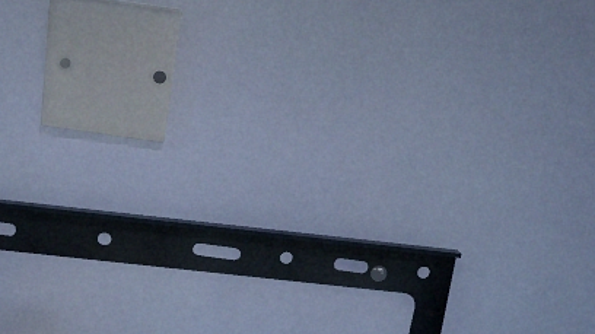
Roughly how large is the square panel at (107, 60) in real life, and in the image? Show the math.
Real span ~ 8.7 cm
Edges: (98, 134), (116, 0)
Span in the image = sqrt((116 - 98)**2 + (134 - 0)**2) = 135 px
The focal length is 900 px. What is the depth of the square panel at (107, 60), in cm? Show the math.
Distance = focal length * real span / span in the image = 900 * 8.7 / 135 = 58.0 cm
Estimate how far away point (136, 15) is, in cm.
56.3
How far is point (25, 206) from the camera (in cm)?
58.8
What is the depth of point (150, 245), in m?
0.605
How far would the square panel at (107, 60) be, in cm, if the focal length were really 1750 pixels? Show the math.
Distance = focal length * real span / span in the image = 1750 * 8.7 / 135 = 112.8 cm
